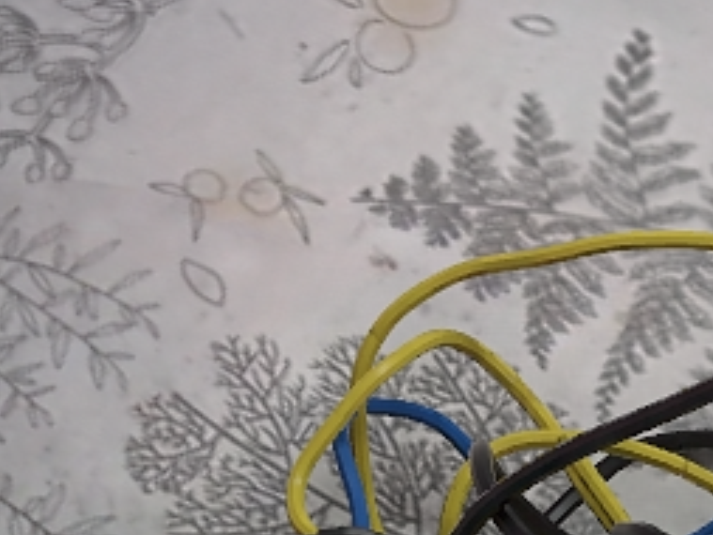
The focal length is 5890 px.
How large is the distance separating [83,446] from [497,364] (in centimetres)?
6.5

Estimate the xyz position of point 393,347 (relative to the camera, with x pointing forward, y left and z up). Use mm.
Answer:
(895, -6, -12)

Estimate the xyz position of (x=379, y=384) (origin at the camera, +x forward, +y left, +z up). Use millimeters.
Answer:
(857, -3, -17)

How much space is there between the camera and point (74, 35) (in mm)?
921

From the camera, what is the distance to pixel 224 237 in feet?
2.96

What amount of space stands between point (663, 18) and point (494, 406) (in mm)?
75

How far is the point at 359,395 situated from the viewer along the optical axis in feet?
2.81

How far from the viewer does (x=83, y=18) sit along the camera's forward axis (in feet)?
3.03

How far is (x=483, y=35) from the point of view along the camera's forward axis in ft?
3.03

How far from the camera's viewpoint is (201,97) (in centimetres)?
91.6

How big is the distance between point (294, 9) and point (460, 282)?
5.5 centimetres

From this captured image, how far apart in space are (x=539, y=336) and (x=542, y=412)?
0.111ft

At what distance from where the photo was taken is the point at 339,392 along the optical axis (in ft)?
2.92

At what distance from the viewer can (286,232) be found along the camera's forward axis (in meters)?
0.90
